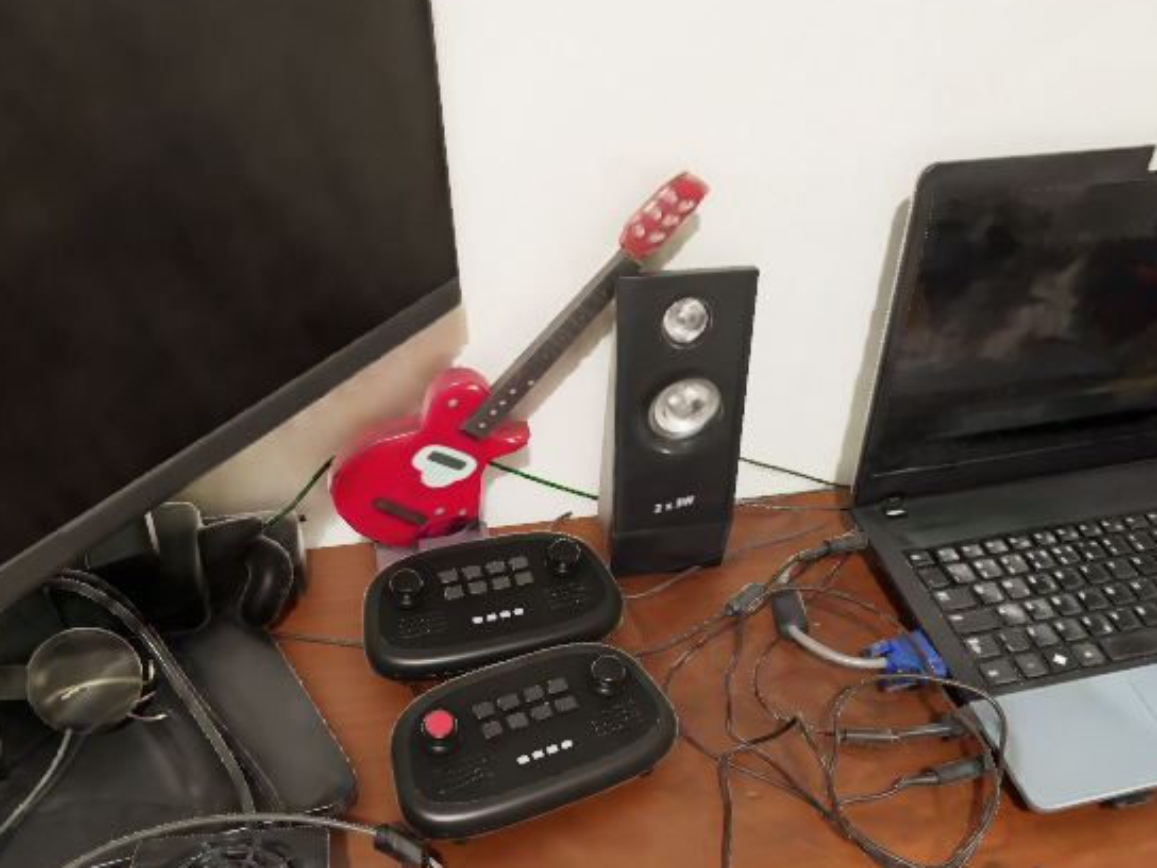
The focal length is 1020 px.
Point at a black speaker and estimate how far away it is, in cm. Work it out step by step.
Position in the image: (664, 494)
Edge pixels: (604, 415), (741, 426)
Span in the image = √((741 - 604)² + (426 - 415)²) = 137 px
True span ≈ 8.7 cm
Depth = focal length × true span / span in the image = 1020 × 8.7 / 137 = 64.8 cm
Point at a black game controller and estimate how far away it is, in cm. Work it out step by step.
Position in the image: (509, 745)
Edge pixels: (393, 785), (658, 687)
Span in the image = √((658 - 393)² + (785 - 687)²) = 283 px
True span ≈ 14.9 cm
Depth = focal length × true span / span in the image = 1020 × 14.9 / 283 = 53.7 cm
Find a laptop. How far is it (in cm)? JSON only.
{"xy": [1102, 418], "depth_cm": 69.0}
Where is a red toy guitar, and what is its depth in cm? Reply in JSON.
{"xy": [424, 490], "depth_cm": 61.5}
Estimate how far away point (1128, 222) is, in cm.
59.4
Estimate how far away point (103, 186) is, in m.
0.343
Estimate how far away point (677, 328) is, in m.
0.560
